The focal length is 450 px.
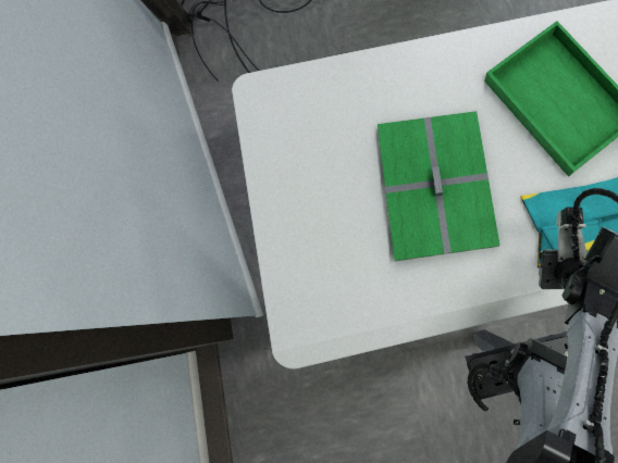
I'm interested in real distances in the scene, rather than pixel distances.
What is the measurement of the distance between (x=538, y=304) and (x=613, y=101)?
1.577ft

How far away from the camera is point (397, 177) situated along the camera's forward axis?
919mm

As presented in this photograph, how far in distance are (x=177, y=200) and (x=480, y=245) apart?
95.6 cm

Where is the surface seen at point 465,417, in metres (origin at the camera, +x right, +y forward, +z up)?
(0.573, 1.512, -0.657)

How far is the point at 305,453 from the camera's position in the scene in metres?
1.654

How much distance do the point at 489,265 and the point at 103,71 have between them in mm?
1142

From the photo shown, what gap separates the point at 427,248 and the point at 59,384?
31.44 inches

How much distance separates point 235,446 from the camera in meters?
1.727

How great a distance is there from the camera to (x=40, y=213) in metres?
0.994

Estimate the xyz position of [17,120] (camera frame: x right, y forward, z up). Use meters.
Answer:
(-0.500, 1.024, 0.215)

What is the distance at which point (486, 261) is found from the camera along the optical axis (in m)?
0.859

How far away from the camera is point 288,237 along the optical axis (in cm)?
98.4

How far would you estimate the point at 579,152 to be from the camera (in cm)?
83.2

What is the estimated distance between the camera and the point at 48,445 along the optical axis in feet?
3.467
